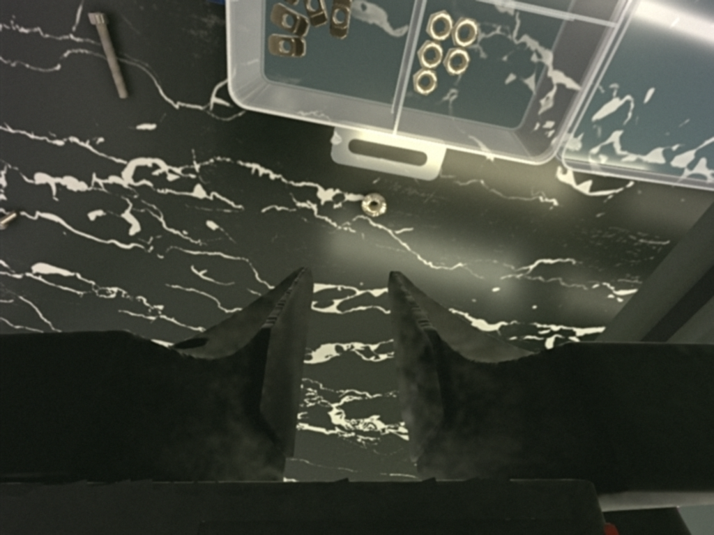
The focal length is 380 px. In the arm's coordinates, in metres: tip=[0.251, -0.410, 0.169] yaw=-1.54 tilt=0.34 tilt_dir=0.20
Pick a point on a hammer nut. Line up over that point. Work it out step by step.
Hammer nut: at (279, 19)
Going straight down, the gripper lands at: (360, 184)
Error right in the picture ≈ -0.034 m
Error up in the picture ≈ 0.074 m
Picture right, in the arm's axes = (cos(yaw), sin(yaw)) = (cos(-1.54), sin(-1.54)) = (0.031, -1.000)
Picture up, in the arm's axes = (-sin(yaw), cos(yaw)) = (1.000, 0.031)
Move = error right × picture right + error up × picture up = -0.034 × (0.031, -1.000) + 0.074 × (1.000, 0.031) = (0.073, 0.036) m
New position = tip + move = (0.251, -0.410) + (0.073, 0.036) = (0.324, -0.374) m
Distance to move = √(0.073² + 0.036²) = 0.081 m
Lined up before moving (within 0.02 m)? 0.081 ≥ 0.02, so no
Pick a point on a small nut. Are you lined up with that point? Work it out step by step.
Small nut: at (441, 36)
Going straight down, the gripper lands at: (360, 184)
Error right in the picture ≈ 0.033 m
Error up in the picture ≈ 0.069 m
Picture right, in the arm's axes = (cos(yaw), sin(yaw)) = (cos(-1.54), sin(-1.54)) = (0.031, -1.000)
Picture up, in the arm's axes = (-sin(yaw), cos(yaw)) = (1.000, 0.031)
Move = error right × picture right + error up × picture up = 0.033 × (0.031, -1.000) + 0.069 × (1.000, 0.031) = (0.070, -0.031) m
New position = tip + move = (0.251, -0.410) + (0.070, -0.031) = (0.321, -0.441) m
Distance to move = √(0.070² + (-0.031)²) = 0.077 m
Lined up (within 0.02 m)? 0.077 ≥ 0.02, so no
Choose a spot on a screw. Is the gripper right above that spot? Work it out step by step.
Screw: at (102, 20)
Going straight down, the gripper lands at: (360, 184)
Error right in the picture ≈ -0.110 m
Error up in the picture ≈ 0.073 m
Picture right, in the arm's axes = (cos(yaw), sin(yaw)) = (cos(-1.54), sin(-1.54)) = (0.031, -1.000)
Picture up, in the arm's axes = (-sin(yaw), cos(yaw)) = (1.000, 0.031)
Move = error right × picture right + error up × picture up = -0.110 × (0.031, -1.000) + 0.073 × (1.000, 0.031) = (0.070, 0.112) m
New position = tip + move = (0.251, -0.410) + (0.070, 0.112) = (0.321, -0.298) m
Distance to move = √(0.070² + 0.112²) = 0.132 m
Lined up (within 0.02 m)? 0.132 ≥ 0.02, so no
